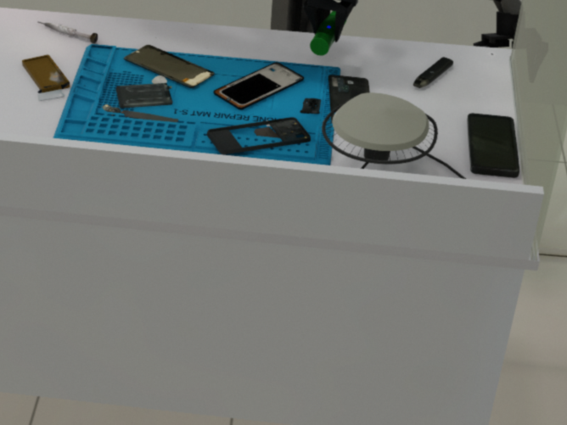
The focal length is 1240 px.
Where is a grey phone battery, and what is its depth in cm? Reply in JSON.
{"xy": [144, 97], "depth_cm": 209.4}
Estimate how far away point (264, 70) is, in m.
2.18
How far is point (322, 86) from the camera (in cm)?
215.5
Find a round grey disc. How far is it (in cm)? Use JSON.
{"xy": [369, 131], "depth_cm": 186.5}
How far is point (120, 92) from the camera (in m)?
2.10
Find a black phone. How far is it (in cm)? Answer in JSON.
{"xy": [488, 153], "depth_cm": 199.4}
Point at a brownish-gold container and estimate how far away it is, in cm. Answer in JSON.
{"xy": [42, 72], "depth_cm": 214.8}
